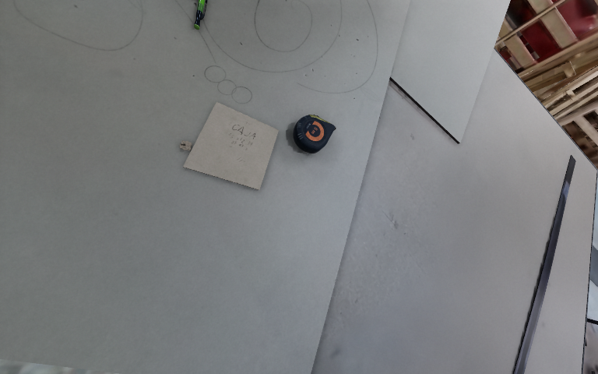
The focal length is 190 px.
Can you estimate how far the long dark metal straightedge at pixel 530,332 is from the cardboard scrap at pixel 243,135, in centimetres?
~84.8 cm
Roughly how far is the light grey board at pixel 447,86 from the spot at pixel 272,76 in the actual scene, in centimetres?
~51.8 cm
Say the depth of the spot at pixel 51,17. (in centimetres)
~27.1 cm
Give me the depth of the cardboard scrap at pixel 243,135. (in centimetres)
~33.2 cm
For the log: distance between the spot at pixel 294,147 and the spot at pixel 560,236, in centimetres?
~92.4 cm
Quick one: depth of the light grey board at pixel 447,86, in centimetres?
~56.0 cm
